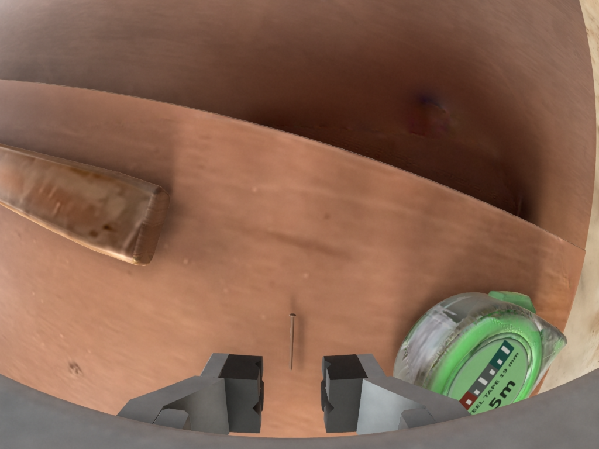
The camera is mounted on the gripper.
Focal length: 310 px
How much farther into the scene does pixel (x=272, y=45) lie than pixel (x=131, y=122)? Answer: Roughly 44 millimetres
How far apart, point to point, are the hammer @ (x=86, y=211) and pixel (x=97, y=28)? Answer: Roughly 154 millimetres
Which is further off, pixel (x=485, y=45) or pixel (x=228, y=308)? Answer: Pixel (x=485, y=45)
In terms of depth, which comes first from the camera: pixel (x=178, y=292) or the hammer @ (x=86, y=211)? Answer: The hammer @ (x=86, y=211)
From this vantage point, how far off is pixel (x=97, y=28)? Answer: Roughly 146 millimetres
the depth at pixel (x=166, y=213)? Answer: Roughly 107 millimetres
